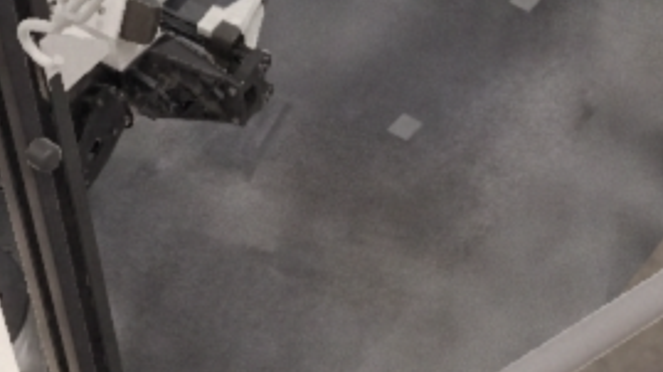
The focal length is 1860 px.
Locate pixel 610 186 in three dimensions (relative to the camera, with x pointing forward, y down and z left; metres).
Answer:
(1.402, 0.000, -0.210)

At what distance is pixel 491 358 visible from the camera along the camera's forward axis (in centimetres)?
130.9

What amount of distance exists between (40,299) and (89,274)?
0.022 metres

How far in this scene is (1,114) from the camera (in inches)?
24.72

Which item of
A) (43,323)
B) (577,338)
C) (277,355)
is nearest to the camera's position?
(577,338)

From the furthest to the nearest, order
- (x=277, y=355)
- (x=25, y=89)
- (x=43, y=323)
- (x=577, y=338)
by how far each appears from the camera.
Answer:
(x=277, y=355) → (x=43, y=323) → (x=25, y=89) → (x=577, y=338)

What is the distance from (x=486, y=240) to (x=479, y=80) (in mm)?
159

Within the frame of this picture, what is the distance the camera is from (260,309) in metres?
1.341

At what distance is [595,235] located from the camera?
1374mm

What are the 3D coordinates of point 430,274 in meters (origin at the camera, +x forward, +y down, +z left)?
(1.356, 0.064, -0.072)

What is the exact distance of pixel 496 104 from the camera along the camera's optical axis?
1.457 m

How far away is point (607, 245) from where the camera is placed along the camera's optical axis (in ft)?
4.487

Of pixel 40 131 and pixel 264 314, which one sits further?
pixel 264 314

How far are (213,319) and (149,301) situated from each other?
0.163ft

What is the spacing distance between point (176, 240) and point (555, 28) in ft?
1.192

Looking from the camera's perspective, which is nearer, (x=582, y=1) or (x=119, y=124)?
(x=119, y=124)

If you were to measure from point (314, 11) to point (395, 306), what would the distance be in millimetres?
304

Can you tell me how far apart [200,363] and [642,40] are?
0.456 m

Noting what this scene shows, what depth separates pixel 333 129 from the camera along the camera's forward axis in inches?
56.93

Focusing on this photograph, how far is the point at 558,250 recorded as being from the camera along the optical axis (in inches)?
53.79

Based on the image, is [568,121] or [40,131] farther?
[568,121]

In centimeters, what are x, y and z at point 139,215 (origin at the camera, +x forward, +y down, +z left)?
(139.8, 2.2, 14.4)

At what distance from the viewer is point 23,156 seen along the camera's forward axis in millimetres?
629
